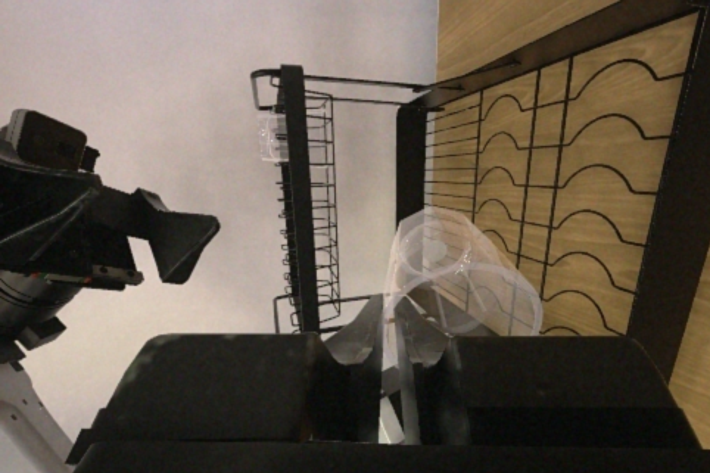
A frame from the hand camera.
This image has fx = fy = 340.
**hmm, the black wire dish rack at (687, 246)... left of my hand or right? Reply in plain English.**
Compared with the jaws, the black wire dish rack at (687, 246) is off to the right.

**If the hand keeps moving straight where it points, how far until the fingertips are level with the black wire dish rack at (687, 246)? Reply in plain English.**
The approach depth from the fingertips to the black wire dish rack at (687, 246) is about 5.4cm.

